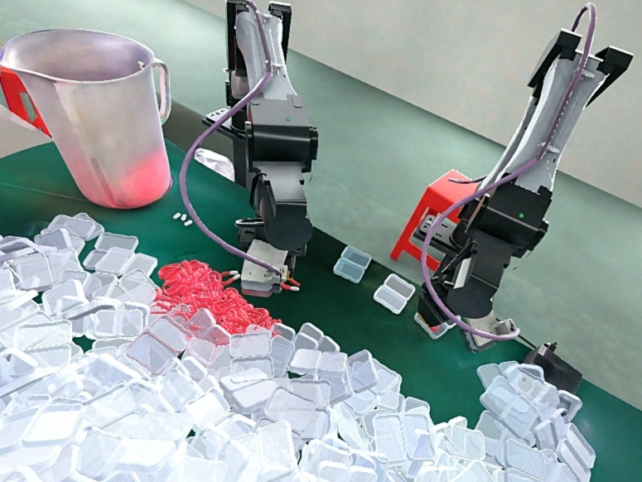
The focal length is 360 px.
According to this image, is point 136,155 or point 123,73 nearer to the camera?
point 136,155

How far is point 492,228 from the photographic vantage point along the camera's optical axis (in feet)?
1.441

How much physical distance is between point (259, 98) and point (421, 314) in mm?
407

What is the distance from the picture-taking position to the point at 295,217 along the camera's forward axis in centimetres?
42.7

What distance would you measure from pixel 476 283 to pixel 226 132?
2.496 feet

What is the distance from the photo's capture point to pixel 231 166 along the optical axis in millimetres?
1670

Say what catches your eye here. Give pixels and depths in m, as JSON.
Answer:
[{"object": "open clear box", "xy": [352, 259], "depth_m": 0.732}, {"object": "translucent plastic container", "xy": [90, 75], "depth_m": 0.714}]

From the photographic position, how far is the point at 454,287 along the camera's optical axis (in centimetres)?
43.6

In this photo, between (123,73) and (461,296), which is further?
(123,73)

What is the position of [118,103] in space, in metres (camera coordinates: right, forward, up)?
(-0.309, 0.600, 0.209)

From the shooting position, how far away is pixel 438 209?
1.493 meters

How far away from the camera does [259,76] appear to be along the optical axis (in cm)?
47.5

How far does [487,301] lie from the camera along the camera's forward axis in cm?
42.1

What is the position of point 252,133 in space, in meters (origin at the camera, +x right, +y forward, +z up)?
(-0.081, 0.450, 0.128)

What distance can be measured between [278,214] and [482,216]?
0.250 meters

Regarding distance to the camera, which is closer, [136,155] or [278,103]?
[278,103]

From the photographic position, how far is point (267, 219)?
43.5cm

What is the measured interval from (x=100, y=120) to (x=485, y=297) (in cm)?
62.1
